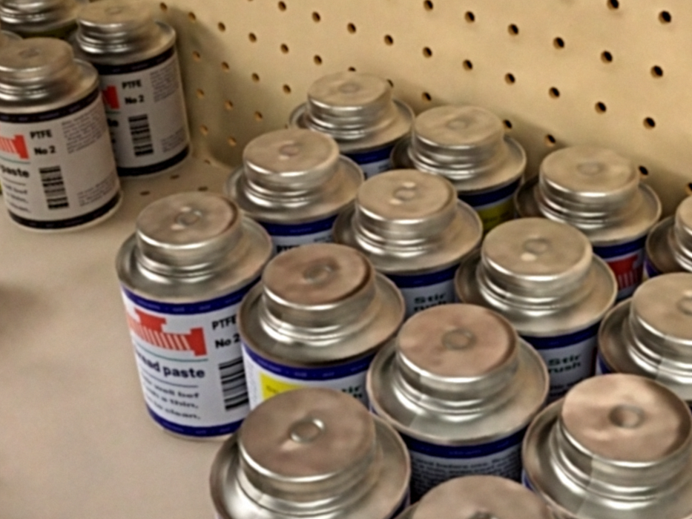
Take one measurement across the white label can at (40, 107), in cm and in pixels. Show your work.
True size ≈ 11.1 cm
Endpoints: (27, 38), (66, 232)
Size in the image = √((66 − 27)² + (232 − 38)²) = 198 px
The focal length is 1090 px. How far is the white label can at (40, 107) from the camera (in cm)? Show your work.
Distance = focal length × true size / size in the image = 1090 × 11.1 / 198 = 61.1 cm
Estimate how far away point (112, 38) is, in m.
0.638
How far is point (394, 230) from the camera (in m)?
0.458
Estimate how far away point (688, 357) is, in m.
0.392
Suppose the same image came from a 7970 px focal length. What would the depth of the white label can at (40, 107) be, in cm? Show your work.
Distance = focal length × true size / size in the image = 7970 × 11.1 / 198 = 446.8 cm
